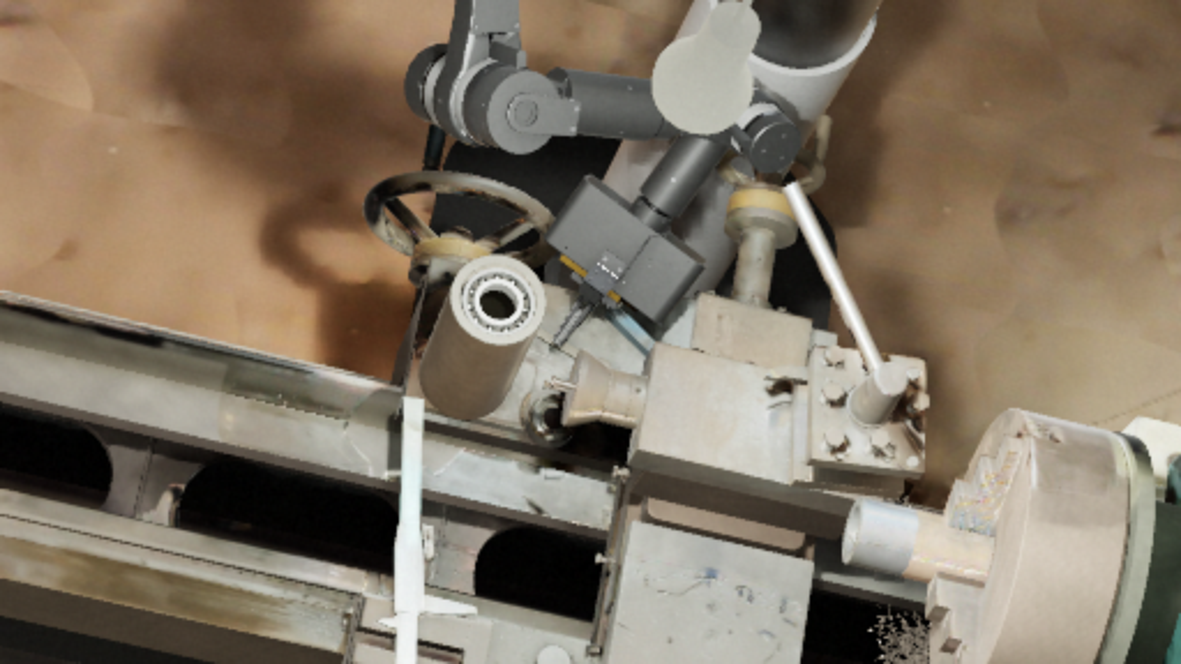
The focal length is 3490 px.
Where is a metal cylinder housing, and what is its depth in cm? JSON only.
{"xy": [455, 374], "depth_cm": 333.8}
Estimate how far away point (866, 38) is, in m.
3.563
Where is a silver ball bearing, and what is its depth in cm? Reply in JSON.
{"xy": [513, 282], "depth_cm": 329.6}
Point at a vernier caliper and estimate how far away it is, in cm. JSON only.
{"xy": [404, 591], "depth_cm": 330.3}
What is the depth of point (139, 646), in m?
3.520
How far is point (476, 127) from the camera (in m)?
3.060
